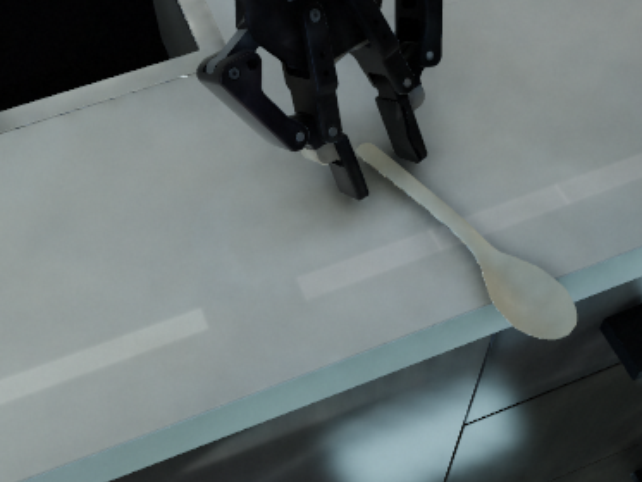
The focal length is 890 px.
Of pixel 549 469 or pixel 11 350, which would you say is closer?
pixel 11 350

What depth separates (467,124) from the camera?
50.3 centimetres

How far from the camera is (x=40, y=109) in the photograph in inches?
20.11

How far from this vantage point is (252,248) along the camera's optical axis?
0.46 metres

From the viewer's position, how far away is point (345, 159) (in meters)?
0.45

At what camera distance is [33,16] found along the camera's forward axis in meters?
0.66

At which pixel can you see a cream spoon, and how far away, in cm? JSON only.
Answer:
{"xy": [534, 314], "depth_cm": 43.8}

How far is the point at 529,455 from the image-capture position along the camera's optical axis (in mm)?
785

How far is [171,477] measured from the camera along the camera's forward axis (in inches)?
19.69

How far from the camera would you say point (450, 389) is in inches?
22.22

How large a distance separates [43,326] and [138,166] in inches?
4.14

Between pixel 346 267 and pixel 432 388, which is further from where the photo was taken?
pixel 432 388

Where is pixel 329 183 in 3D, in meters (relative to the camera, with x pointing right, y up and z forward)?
(0.005, 0.031, 0.483)

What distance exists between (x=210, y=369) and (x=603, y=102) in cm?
26.7

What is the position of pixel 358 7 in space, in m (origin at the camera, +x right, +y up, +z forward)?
(0.018, 0.111, 0.424)

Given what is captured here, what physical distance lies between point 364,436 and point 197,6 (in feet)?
0.96

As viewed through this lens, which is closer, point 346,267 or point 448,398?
point 346,267

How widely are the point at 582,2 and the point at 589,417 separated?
14.28 inches
